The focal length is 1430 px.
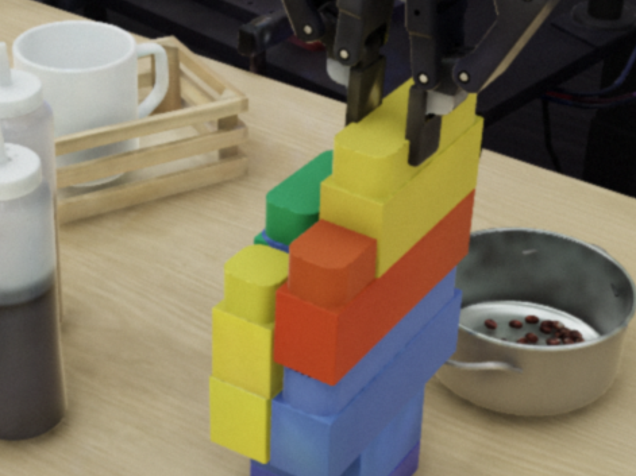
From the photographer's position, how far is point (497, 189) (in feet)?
3.260

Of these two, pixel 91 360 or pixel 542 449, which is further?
pixel 91 360

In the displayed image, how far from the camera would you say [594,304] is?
84.0 cm

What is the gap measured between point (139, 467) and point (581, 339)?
26.8 cm

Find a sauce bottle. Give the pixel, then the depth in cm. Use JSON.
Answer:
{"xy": [26, 322], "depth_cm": 71.5}

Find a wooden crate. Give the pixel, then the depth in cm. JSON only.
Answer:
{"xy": [193, 161], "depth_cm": 100.1}

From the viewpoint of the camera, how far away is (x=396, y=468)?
2.351 feet

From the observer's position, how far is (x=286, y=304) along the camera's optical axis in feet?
1.990

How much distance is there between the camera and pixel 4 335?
0.715m

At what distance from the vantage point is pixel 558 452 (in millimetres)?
759

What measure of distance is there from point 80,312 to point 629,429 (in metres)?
0.325

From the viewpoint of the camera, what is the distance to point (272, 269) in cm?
62.4

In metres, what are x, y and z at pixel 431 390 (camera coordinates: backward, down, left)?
(-0.801, 0.086, -0.064)

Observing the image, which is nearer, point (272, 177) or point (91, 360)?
point (91, 360)

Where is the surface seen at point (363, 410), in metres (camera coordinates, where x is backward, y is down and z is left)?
(-0.654, 0.079, -0.021)

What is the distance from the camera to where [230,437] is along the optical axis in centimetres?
66.5

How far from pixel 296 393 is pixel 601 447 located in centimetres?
21.4

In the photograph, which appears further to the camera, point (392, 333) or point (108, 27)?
point (108, 27)

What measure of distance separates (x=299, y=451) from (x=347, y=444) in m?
0.023
